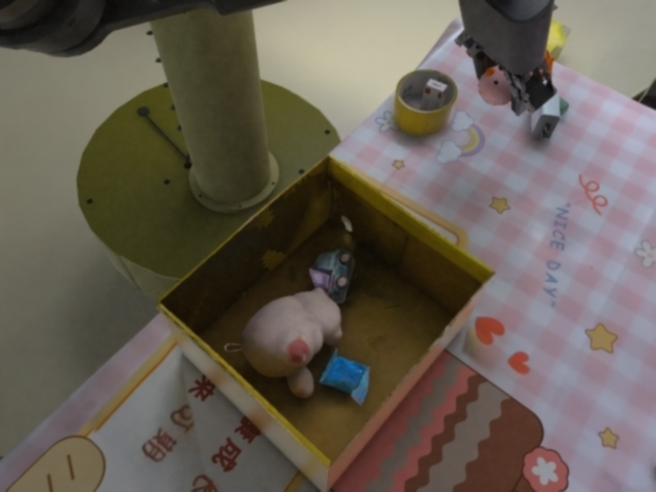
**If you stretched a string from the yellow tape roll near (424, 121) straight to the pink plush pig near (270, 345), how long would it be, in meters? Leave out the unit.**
0.386

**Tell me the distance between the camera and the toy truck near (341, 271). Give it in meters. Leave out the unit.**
0.592

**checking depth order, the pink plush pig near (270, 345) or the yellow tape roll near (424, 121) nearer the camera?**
pink plush pig

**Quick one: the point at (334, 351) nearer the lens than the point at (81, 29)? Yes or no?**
No.

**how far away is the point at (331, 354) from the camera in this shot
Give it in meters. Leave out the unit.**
0.584

